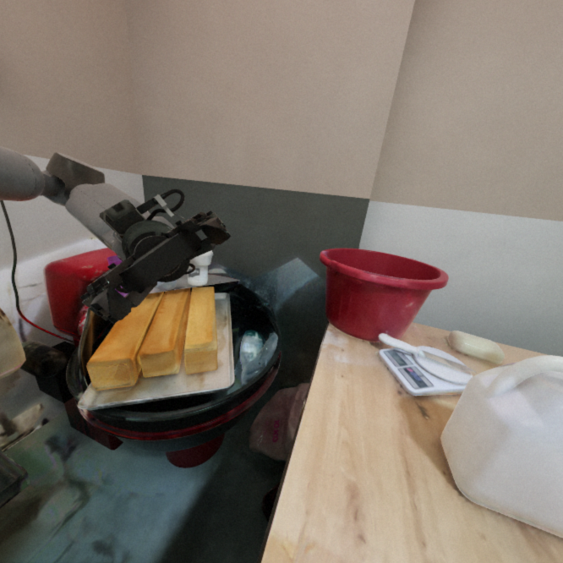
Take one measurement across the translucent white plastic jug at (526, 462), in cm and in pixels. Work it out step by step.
Real size ≈ 24.4 cm
Edge pixels: (526, 359), (526, 523)
Size in pixels = 523 − 359 = 164 px
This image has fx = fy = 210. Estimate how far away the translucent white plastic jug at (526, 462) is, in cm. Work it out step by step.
Depth = focal length × real size ÷ size in pixels = 210 × 24.4 ÷ 164 = 31.2 cm
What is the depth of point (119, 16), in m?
1.118
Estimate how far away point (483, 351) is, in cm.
69.1
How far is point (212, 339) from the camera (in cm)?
74.7
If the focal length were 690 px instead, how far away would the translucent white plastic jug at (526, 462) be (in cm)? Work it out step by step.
Depth = focal length × real size ÷ size in pixels = 690 × 24.4 ÷ 164 = 102.7 cm
